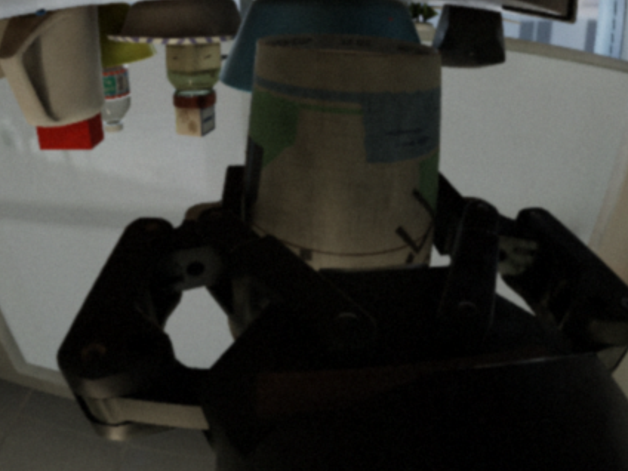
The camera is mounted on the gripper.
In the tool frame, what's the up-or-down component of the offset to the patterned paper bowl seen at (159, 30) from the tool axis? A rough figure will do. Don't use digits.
Five centimetres up
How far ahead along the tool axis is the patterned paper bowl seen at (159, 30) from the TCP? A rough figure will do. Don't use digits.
Twenty centimetres
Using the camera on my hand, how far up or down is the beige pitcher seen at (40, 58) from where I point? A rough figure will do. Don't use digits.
Four centimetres up
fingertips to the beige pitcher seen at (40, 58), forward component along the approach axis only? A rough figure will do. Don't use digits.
Sixteen centimetres
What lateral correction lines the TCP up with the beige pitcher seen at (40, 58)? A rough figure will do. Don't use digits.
Twenty-one centimetres left
